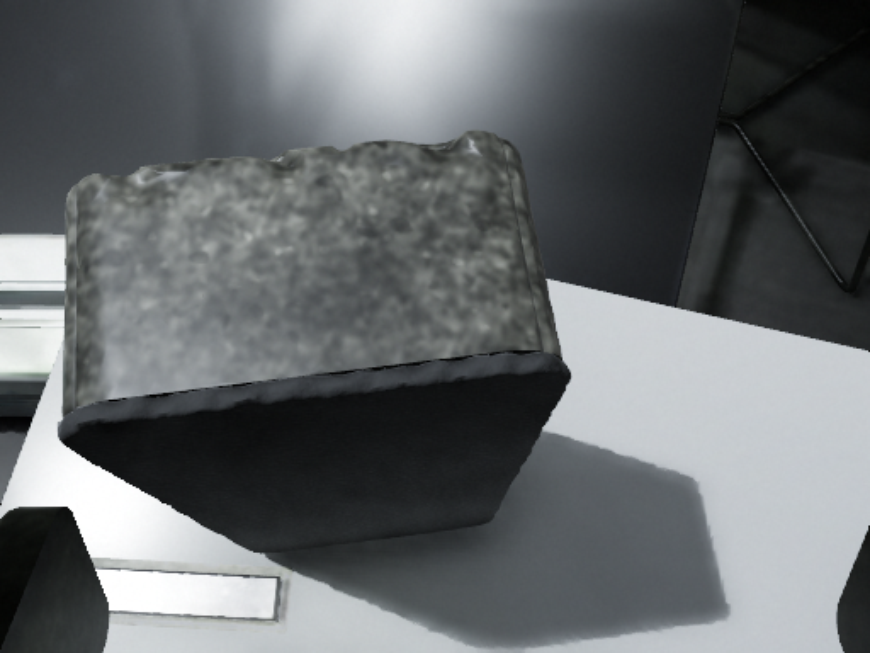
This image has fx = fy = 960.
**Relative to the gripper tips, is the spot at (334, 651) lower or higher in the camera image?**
lower

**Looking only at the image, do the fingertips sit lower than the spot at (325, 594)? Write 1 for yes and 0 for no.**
0

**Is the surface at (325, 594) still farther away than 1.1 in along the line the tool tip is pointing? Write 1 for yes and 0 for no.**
1

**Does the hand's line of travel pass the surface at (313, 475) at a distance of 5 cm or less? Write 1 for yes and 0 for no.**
1

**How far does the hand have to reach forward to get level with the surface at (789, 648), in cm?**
3.9 cm

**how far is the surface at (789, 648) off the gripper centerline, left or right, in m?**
right: 0.072 m

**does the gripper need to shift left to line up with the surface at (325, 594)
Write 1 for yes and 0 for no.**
1

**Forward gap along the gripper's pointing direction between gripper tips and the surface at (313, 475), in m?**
0.006 m

